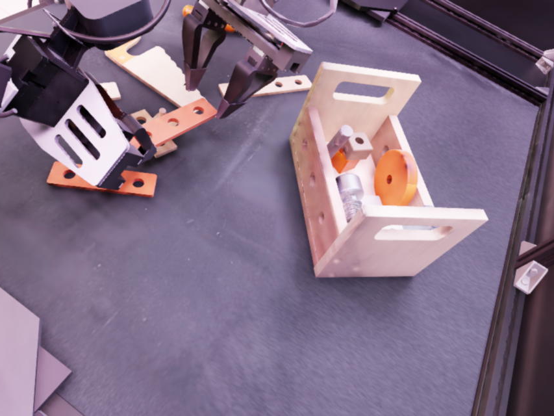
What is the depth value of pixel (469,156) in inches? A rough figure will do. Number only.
24
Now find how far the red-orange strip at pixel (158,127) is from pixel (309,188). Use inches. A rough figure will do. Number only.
7
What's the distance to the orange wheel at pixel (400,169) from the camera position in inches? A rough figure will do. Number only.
18
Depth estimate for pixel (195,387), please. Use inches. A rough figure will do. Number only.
13
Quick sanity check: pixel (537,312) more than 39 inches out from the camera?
no
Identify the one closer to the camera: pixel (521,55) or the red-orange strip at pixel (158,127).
red-orange strip at pixel (158,127)
